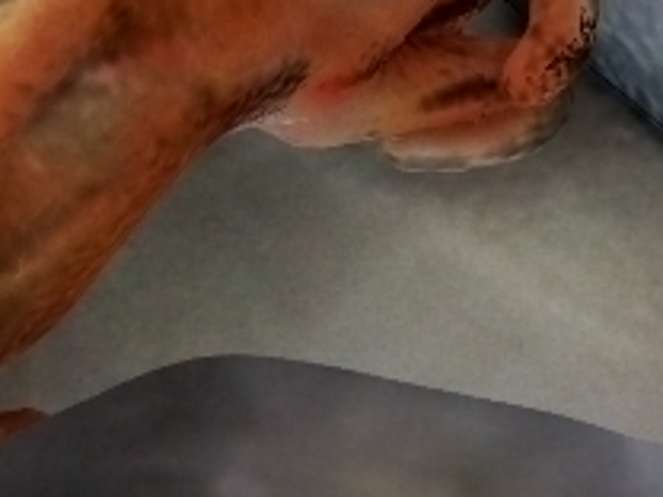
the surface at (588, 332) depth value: 110 cm
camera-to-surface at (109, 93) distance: 94 cm
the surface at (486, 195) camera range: 114 cm
